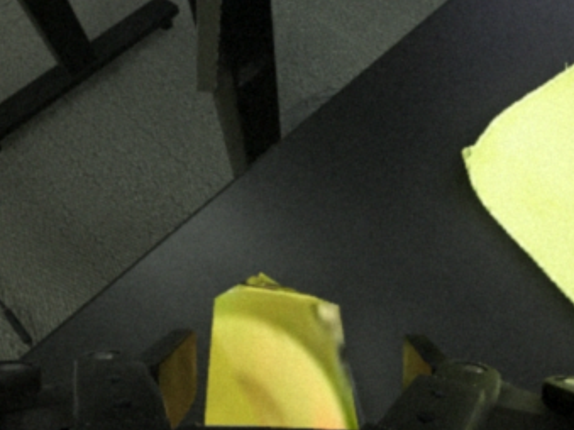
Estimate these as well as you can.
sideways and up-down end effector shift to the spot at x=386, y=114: Right by 45 mm, up by 101 mm
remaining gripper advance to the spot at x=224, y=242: 68 mm
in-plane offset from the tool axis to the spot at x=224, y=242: Left by 37 mm, up by 33 mm
